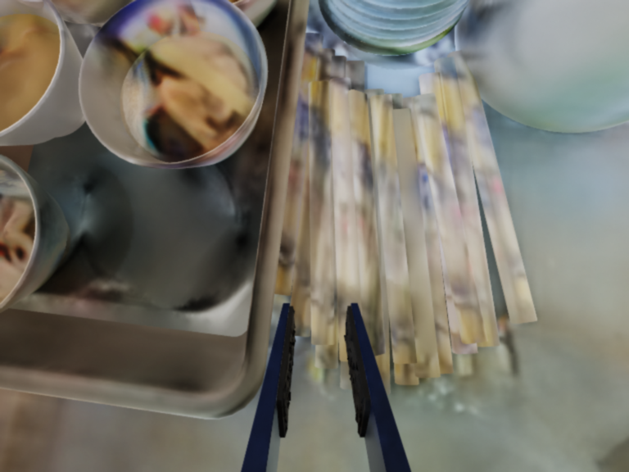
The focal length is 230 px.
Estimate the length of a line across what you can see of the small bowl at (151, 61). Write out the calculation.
True size ≈ 12.4 cm
Opposite edges: (78, 84), (266, 84)
Apparent size = 266 - 78 = 188 px
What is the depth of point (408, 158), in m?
0.188
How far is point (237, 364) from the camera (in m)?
0.156
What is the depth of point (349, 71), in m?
0.206
